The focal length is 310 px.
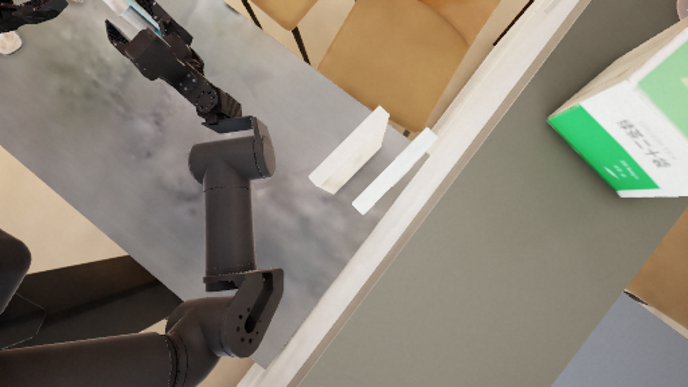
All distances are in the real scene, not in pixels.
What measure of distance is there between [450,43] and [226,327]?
3.224 ft

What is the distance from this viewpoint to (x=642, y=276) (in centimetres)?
88.4

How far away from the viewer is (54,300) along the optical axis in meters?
0.558

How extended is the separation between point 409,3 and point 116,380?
3.674ft

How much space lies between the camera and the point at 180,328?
1.278ft

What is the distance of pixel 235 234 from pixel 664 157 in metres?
0.462

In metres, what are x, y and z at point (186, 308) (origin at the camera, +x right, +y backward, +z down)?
(-0.220, -0.427, 0.160)

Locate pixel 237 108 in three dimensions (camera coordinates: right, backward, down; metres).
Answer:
(-0.189, -0.541, -0.151)

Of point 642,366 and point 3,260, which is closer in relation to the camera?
point 3,260

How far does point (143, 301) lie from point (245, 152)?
0.549 m

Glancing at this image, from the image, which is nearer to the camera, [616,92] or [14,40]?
[616,92]

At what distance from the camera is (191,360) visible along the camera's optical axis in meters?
0.363

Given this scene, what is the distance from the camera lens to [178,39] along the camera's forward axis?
1.648 feet

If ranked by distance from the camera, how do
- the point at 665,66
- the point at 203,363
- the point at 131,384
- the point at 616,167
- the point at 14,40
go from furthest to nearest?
the point at 14,40 → the point at 203,363 → the point at 131,384 → the point at 616,167 → the point at 665,66

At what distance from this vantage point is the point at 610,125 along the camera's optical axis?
19.9cm

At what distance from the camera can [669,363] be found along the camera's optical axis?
0.621m

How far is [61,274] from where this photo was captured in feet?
2.082
